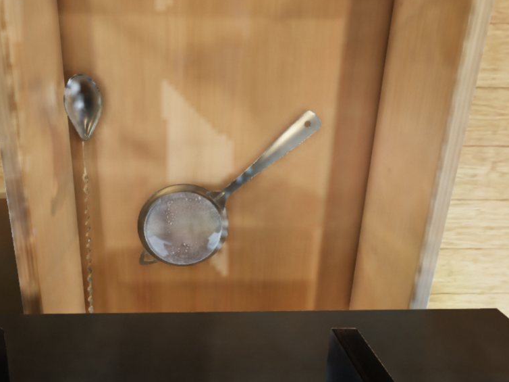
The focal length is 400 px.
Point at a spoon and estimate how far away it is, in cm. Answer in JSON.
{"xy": [78, 88], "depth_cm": 28.8}
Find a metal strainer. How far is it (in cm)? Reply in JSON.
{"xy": [167, 222], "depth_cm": 32.0}
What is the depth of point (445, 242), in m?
1.03
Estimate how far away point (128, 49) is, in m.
0.29
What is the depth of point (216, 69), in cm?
29.9
